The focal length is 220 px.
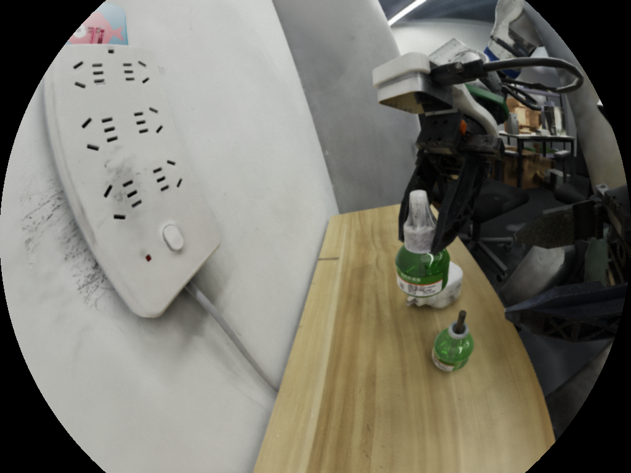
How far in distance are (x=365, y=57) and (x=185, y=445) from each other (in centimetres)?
107.5

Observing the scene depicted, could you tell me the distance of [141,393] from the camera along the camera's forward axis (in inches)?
3.18

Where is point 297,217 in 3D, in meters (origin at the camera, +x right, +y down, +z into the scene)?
(-0.034, -0.037, 0.416)

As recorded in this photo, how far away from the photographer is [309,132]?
0.629 metres

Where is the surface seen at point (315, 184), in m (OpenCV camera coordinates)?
(-0.001, -0.143, 0.586)

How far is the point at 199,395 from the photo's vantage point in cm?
12.4

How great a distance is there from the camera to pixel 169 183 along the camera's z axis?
0.117 metres

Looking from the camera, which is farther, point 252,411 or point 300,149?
point 300,149

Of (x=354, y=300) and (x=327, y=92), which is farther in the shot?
(x=327, y=92)

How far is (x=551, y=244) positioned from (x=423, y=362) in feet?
0.575

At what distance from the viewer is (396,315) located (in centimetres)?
26.7

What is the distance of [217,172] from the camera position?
0.679 ft

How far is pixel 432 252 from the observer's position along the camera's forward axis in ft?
0.442

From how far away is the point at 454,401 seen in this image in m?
0.138

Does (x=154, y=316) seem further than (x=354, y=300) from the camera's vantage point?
No

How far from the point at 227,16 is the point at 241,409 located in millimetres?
572

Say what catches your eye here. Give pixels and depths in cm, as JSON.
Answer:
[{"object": "green liquid bottle", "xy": [431, 275], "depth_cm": 13.7}, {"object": "power strip cord", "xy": [194, 289], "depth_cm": 13.7}, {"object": "white power strip", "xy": [110, 108], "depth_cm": 6.8}]

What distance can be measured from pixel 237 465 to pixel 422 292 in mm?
246
